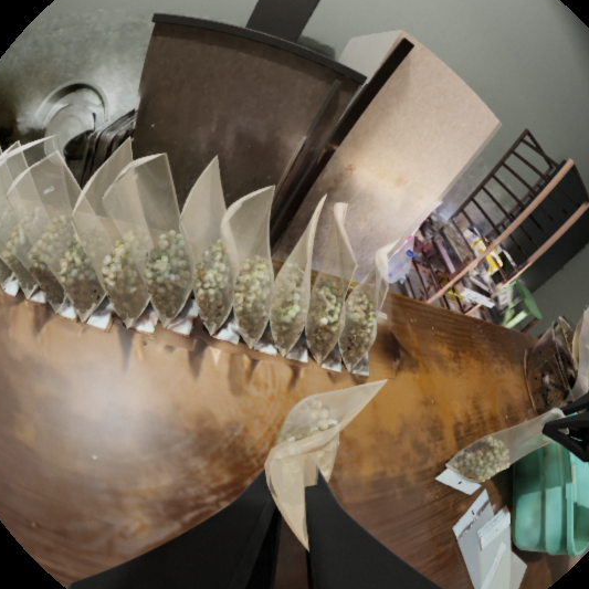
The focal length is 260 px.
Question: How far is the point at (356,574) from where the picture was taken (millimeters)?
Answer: Approx. 22 millimeters.

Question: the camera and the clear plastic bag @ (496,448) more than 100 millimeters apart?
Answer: Yes.

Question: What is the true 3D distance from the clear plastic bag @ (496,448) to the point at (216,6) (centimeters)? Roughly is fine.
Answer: Approx. 184 centimeters.

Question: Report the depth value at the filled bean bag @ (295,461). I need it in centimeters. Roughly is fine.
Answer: Approx. 6 centimeters.

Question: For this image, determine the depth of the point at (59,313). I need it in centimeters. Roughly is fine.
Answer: Approx. 18 centimeters.

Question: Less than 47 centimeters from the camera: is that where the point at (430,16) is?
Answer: No.

